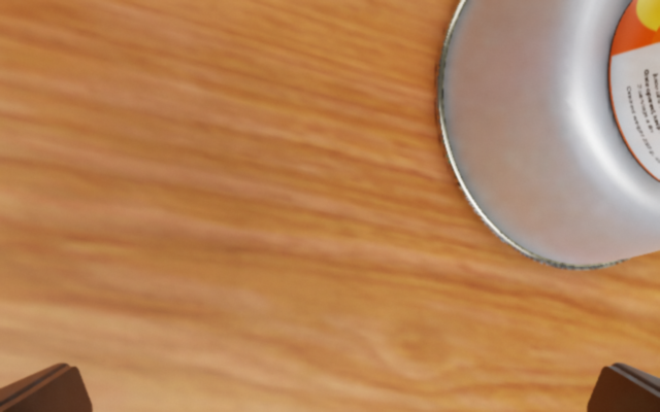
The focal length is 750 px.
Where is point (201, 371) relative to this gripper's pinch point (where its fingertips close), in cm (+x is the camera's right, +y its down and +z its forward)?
(-3.8, 2.1, 10.6)

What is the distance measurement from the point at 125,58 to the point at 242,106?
0.117ft

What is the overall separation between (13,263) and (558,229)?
0.158 m

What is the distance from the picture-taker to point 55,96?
0.664 feet

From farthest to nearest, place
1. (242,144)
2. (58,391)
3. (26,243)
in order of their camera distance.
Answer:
(242,144), (26,243), (58,391)

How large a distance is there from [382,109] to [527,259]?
2.88 inches

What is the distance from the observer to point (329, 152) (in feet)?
0.759

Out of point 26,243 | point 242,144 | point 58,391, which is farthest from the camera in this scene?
point 242,144

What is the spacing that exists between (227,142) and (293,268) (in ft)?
0.139

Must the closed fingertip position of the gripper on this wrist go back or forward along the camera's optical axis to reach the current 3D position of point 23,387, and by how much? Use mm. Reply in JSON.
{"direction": "back", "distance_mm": 19}

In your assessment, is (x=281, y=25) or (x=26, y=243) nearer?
(x=26, y=243)

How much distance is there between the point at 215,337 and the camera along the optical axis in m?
0.217

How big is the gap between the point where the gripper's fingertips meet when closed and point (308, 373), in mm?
121

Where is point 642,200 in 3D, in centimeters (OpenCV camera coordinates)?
(8.9, -0.2, 21.3)

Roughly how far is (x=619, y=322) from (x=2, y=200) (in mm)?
209

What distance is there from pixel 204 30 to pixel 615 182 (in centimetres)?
12.5

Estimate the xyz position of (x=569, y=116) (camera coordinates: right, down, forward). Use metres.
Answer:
(0.066, -0.025, 0.208)

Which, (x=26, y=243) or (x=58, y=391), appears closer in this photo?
(x=58, y=391)

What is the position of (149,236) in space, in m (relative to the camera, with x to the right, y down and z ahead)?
(-0.051, 0.009, 0.211)

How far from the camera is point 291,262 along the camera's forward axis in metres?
0.226

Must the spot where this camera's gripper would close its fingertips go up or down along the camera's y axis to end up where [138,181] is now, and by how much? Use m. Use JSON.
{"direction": "up", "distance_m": 0.033}

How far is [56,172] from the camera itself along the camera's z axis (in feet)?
0.663

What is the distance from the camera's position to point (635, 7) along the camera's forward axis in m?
0.206

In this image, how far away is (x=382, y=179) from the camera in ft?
0.780

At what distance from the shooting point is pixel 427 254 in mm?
243

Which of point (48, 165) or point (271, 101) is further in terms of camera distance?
point (271, 101)

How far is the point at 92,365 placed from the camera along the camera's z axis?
0.670 ft
